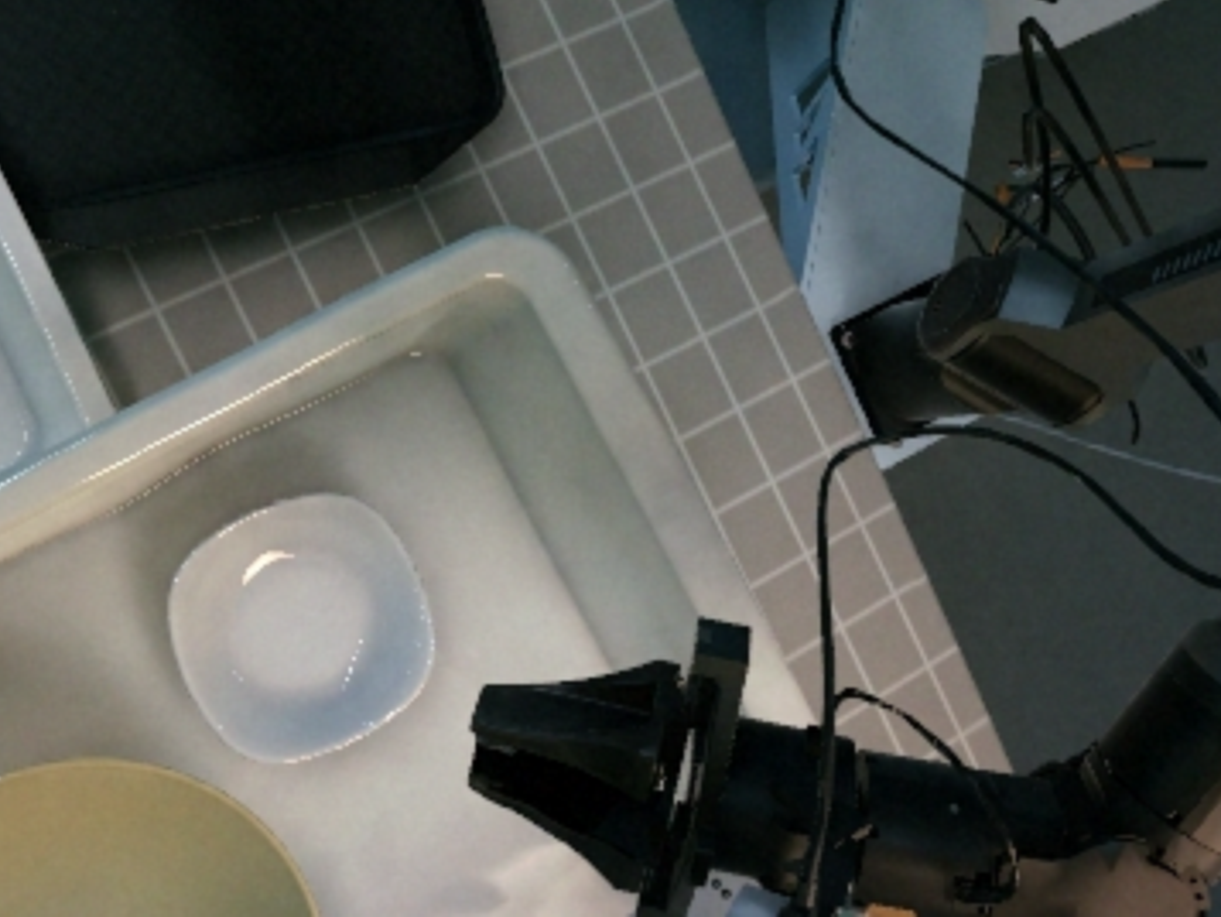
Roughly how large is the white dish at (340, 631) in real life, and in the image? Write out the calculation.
True span: about 12.7 cm
Opposite edges: (184, 685), (416, 569)
Apparent span = sqrt((416 - 184)^2 + (685 - 569)^2) = 259 px
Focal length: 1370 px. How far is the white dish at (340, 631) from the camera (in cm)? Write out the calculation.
Depth = focal length * true span / apparent span = 1370 * 12.7 / 259 = 67.2 cm
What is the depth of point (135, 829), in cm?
65.4
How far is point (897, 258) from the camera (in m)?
0.86
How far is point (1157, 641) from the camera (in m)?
1.76
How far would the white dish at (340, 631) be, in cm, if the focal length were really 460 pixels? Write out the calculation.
Depth = focal length * true span / apparent span = 460 * 12.7 / 259 = 22.6 cm
